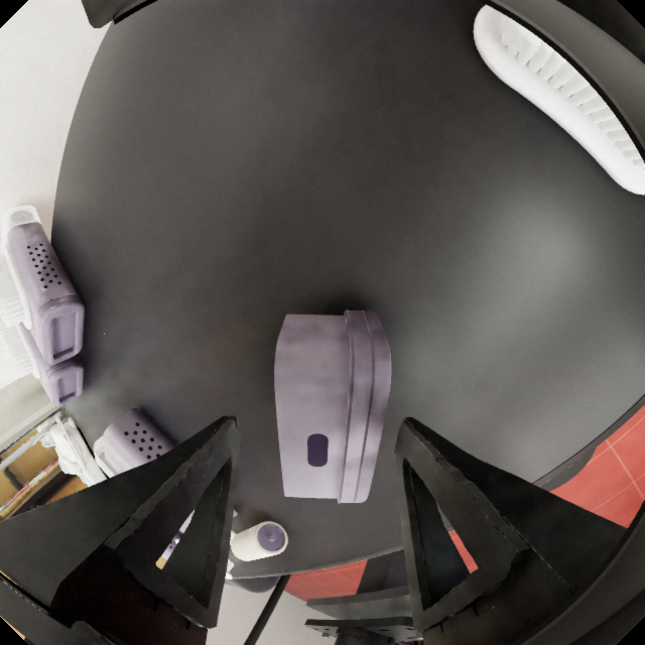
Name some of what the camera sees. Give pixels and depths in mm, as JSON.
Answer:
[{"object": "cream lint roller", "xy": [251, 547], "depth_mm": 188}, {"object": "end cap", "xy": [343, 439], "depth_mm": 88}, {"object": "purple perforated housing", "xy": [43, 267], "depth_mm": 173}, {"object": "clear cap", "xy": [12, 215], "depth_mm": 163}]

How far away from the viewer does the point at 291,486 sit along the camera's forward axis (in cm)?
9.8

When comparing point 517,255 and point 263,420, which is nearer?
point 517,255

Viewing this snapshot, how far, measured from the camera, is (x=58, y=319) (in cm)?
18.1

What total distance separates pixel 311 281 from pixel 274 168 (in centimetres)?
4.8

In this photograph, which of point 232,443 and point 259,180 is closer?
point 232,443

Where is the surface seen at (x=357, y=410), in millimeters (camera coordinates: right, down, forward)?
(10, 25, 81)

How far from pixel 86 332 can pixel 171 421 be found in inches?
4.68

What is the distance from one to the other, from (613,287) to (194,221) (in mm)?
183

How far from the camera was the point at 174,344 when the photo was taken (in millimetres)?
165

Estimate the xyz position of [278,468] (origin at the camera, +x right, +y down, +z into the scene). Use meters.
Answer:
(-0.028, 0.092, 0.173)

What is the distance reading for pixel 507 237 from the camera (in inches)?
3.43

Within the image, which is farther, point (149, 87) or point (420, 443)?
point (149, 87)

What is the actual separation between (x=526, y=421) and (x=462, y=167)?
0.108 m

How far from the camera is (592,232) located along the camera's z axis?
7.3 centimetres

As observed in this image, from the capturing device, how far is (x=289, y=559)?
236mm

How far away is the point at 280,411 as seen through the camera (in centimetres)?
8.4

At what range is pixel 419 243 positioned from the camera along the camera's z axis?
0.099 m
